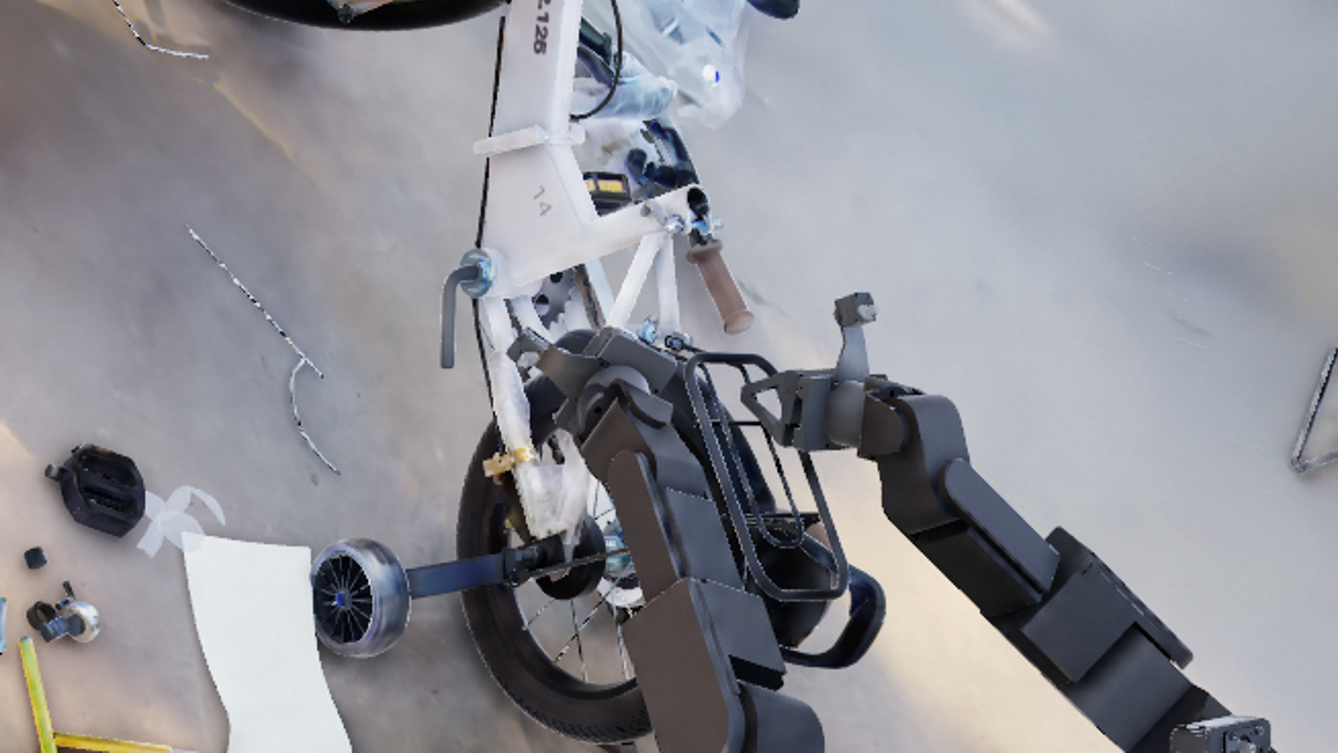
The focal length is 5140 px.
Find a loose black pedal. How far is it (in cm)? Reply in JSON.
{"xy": [109, 494], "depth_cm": 442.1}
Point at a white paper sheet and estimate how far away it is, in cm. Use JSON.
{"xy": [277, 659], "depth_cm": 446.9}
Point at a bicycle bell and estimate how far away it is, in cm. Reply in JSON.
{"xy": [86, 616], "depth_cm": 430.0}
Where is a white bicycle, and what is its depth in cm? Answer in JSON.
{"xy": [553, 246], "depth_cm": 461.3}
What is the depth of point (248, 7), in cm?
490.3
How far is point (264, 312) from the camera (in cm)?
471.3
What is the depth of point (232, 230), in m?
4.747
